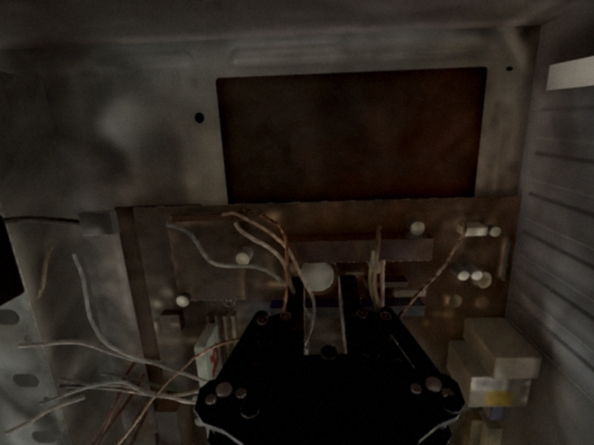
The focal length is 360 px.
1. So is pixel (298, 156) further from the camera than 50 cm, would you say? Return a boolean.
false
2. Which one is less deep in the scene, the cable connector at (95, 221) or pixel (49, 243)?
cable connector at (95, 221)
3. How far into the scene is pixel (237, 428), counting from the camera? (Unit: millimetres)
112
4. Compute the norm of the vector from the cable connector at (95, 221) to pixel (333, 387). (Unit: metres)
0.116
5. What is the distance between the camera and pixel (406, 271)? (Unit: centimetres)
20.7
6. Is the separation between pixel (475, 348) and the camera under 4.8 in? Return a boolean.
false
